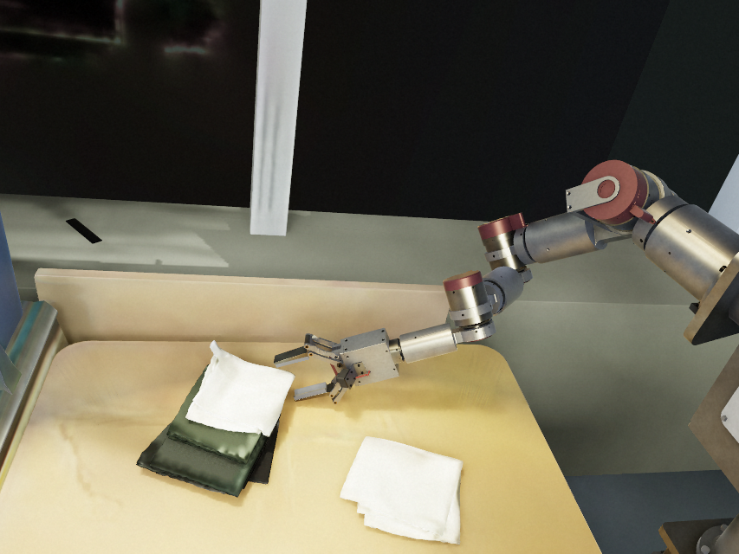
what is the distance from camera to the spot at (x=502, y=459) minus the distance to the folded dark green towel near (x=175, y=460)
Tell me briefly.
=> by 153mm
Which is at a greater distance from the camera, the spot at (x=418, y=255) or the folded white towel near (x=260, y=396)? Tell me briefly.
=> The spot at (x=418, y=255) is further away.
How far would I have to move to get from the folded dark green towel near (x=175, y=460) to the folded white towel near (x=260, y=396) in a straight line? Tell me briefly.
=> 161mm or so.
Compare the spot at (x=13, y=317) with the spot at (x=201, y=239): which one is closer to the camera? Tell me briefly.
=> Pretty sure it's the spot at (x=13, y=317).
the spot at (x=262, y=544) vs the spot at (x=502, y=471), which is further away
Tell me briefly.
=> The spot at (x=502, y=471) is farther.
